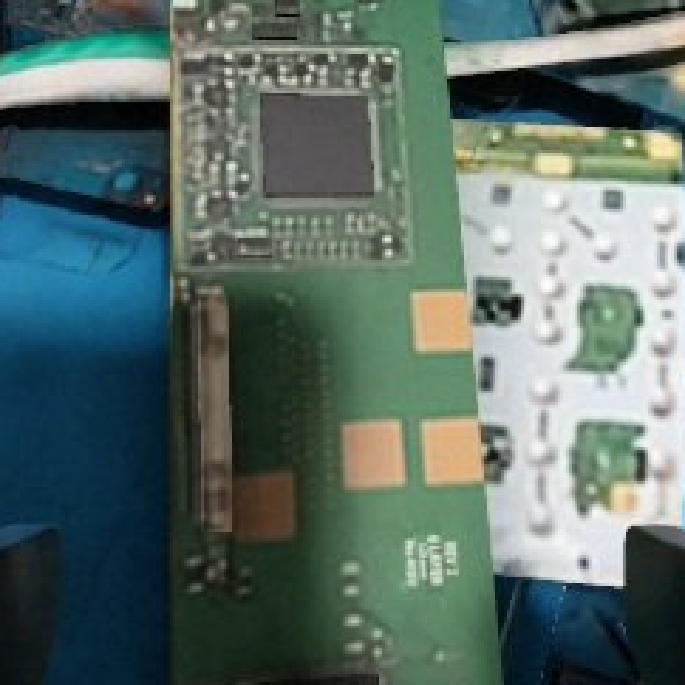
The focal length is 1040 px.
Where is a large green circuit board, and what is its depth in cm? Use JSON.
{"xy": [324, 304], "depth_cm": 13.7}
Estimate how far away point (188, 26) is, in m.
0.145
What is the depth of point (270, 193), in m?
0.139
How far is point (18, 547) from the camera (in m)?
0.087
